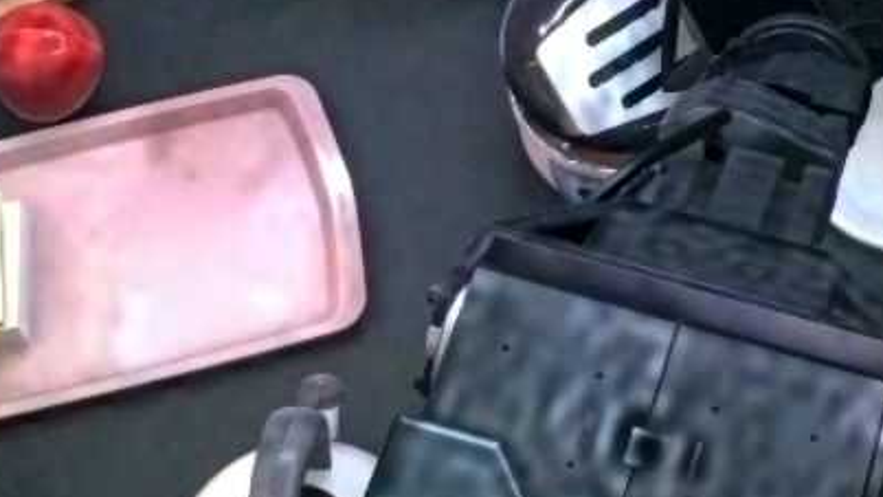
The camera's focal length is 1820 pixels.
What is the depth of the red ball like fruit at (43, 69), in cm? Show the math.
Real span: about 4.7 cm
Edge pixels: (43, 31), (43, 120)
Span in the image = 120 - 31 = 89 px
Depth = focal length * real span / span in the image = 1820 * 4.7 / 89 = 96.1 cm
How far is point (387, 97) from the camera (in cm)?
95.8
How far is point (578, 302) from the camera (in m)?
0.38
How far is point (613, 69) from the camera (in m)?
0.77
